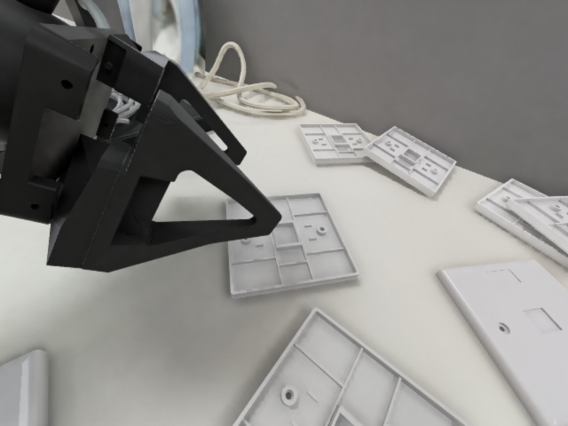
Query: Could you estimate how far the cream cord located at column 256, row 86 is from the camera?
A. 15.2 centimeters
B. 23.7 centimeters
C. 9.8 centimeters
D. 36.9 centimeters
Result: D
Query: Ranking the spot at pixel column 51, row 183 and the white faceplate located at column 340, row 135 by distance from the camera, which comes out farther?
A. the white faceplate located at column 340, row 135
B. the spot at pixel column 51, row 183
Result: A
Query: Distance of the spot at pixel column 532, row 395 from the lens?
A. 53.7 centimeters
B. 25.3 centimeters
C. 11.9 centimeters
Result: C
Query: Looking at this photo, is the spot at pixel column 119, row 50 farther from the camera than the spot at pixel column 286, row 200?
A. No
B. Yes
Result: A
